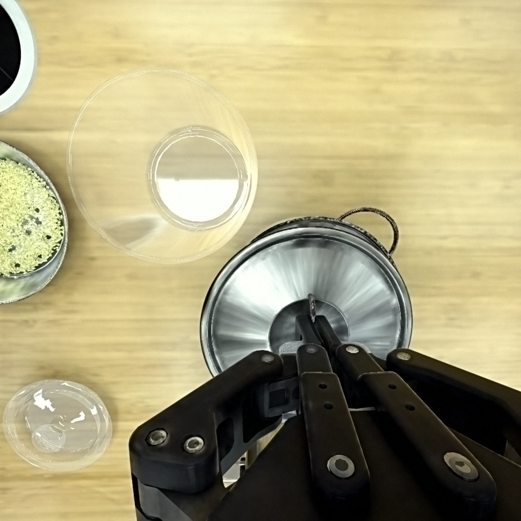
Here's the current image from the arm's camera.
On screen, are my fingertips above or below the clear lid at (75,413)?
Above

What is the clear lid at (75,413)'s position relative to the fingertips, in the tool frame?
7.4 in to the left; 4.5 in down; 3.3 in forward

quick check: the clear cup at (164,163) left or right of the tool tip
Left

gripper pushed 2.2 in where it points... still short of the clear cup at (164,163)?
Yes

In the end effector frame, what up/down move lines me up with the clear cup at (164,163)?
3.7 in up

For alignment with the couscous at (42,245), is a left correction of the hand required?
Yes

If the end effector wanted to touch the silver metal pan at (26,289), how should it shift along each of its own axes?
8.0 in to the left; 0.1 in up; 2.9 in forward

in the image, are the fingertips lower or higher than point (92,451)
Higher

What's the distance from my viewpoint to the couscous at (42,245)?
9.5 in

